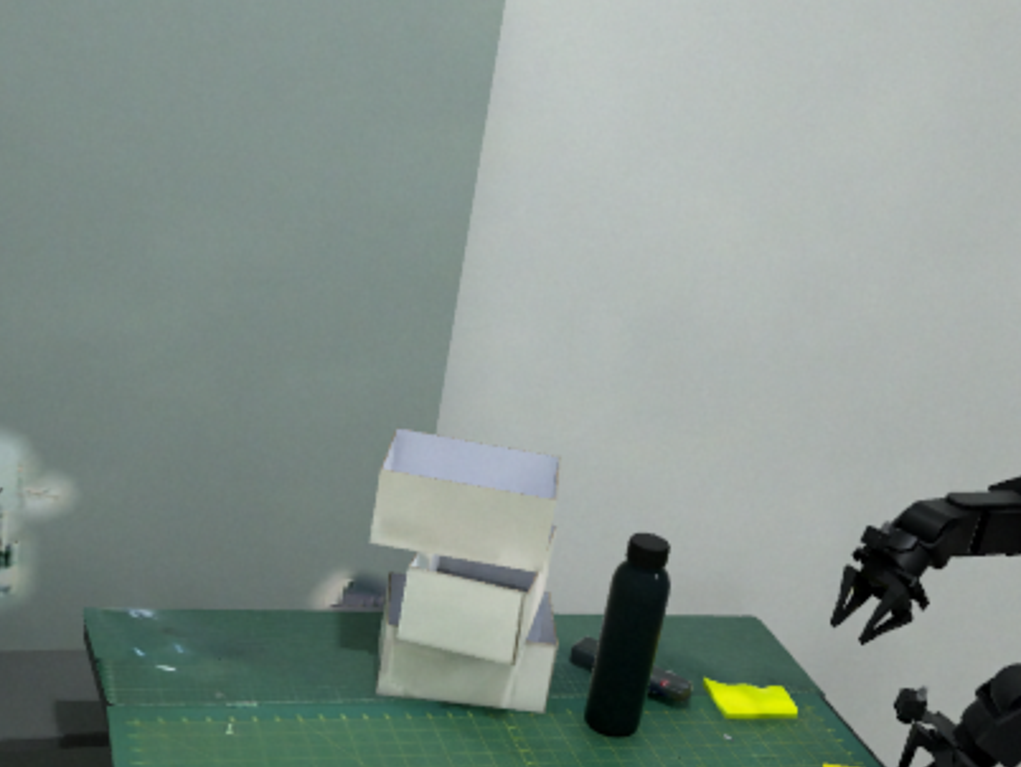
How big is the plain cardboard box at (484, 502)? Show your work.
True size ~ 20.2 cm
Opposite edges: (378, 484), (553, 515)
Size in pixels = sqrt((553 - 378)**2 + (515 - 484)**2) = 178 px
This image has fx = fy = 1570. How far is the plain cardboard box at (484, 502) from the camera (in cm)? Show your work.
Distance from the camera = focal length * true size / size in pixels = 1570 * 20.2 / 178 = 178.2 cm
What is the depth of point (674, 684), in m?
1.963
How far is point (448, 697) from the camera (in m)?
1.875
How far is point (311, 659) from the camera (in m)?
1.916
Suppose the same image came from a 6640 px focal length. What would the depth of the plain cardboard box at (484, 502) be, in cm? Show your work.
Distance from the camera = focal length * true size / size in pixels = 6640 * 20.2 / 178 = 753.5 cm
